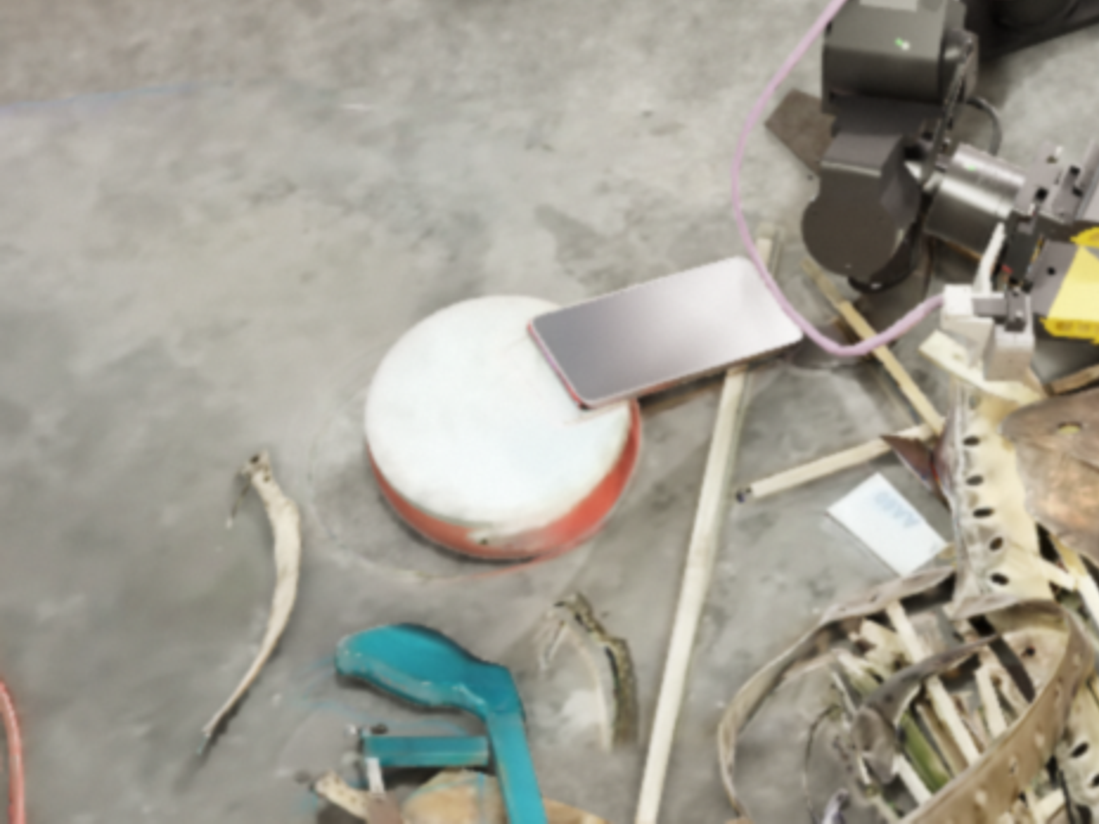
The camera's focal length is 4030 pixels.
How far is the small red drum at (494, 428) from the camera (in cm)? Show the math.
Real size: about 18.0 cm
Endpoints: (412, 328), (581, 534)
Apparent size = sqrt((581 - 412)^2 + (534 - 328)^2) = 266 px
Depth = focal length * real size / apparent size = 4030 * 18.0 / 266 = 272.7 cm
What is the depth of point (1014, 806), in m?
2.402
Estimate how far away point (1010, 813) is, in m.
2.415
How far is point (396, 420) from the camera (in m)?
2.574
